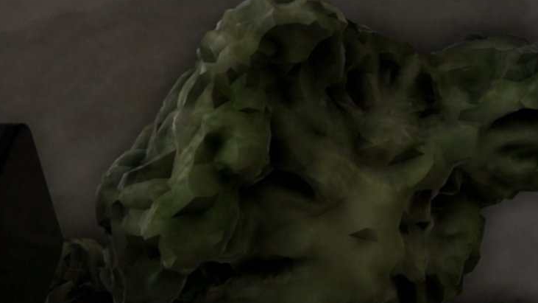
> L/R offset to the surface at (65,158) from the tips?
4.5 cm to the left.
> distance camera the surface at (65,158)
12.9 cm.
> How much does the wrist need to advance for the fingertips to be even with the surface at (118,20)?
2.5 cm.
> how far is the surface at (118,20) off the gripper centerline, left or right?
3.2 cm to the left.
